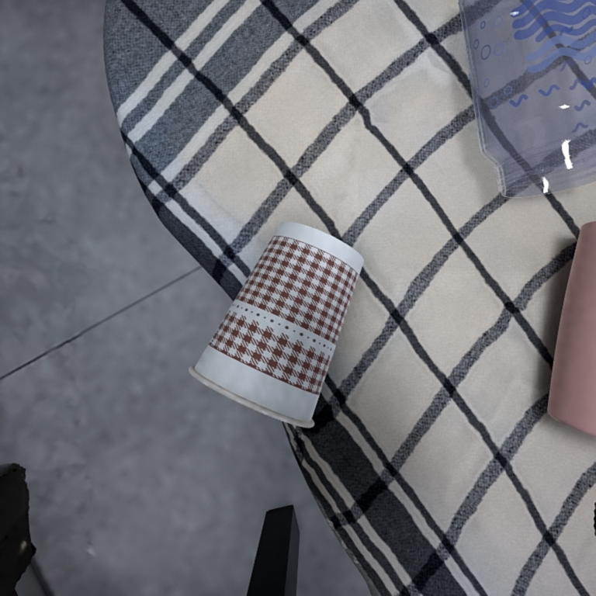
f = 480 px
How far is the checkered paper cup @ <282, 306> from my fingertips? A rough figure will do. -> 6 inches
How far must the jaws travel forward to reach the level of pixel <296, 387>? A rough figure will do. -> 6 inches
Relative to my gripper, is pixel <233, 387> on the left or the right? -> left
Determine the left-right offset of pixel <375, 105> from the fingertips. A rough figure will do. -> 2 inches right
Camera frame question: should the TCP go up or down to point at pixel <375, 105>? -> up
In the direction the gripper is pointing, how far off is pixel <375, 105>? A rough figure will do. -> 10 inches
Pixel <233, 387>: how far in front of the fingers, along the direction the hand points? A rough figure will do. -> 6 inches
